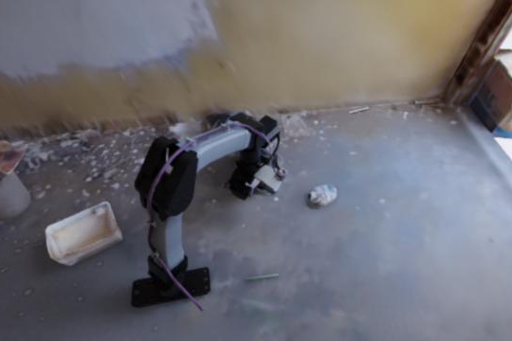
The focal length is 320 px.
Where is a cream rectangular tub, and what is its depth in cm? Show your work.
Location: (99, 235)
Edge pixels: (73, 215), (90, 255)
Apparent size = √((90 - 73)² + (255 - 215)²) = 43 px
True size ≈ 12.7 cm
Distance from the camera = focal length · true size / apparent size = 320 · 12.7 / 43 = 94.5 cm
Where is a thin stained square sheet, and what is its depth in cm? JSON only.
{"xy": [7, 154], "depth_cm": 86.1}
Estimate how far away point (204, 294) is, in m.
0.865
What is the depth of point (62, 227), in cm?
90.5
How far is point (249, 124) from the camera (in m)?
0.734
